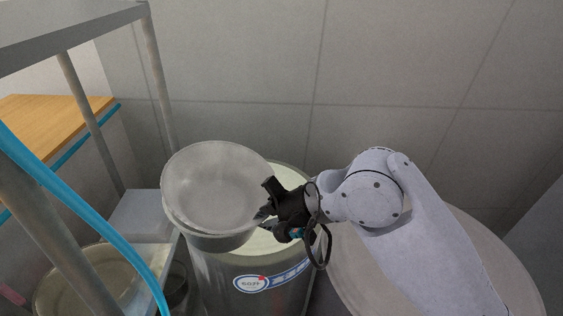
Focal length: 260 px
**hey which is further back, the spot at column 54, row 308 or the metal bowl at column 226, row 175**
the spot at column 54, row 308

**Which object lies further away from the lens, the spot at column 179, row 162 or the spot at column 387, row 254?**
the spot at column 179, row 162

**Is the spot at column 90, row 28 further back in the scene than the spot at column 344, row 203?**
yes

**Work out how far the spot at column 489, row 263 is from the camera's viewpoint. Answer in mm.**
821 millimeters

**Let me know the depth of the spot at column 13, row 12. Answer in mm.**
490 millimeters

